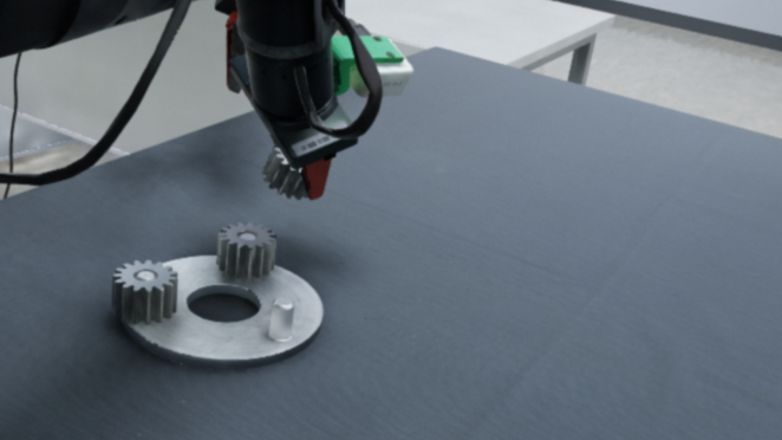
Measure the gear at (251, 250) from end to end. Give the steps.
Physical size ~ 4.2 cm
Endpoints: (217, 248), (275, 252)
Apparent size = sqrt((275 - 217)**2 + (252 - 248)**2) = 58 px
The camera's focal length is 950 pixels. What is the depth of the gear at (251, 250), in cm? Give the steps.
Distance from the camera = focal length * physical size / apparent size = 950 * 4.2 / 58 = 68.8 cm
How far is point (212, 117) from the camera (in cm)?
200.1
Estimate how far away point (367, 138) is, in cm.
101.0
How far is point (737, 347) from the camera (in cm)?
69.6
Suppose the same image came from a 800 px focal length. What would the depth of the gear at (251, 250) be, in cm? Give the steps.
Distance from the camera = focal length * physical size / apparent size = 800 * 4.2 / 58 = 57.9 cm
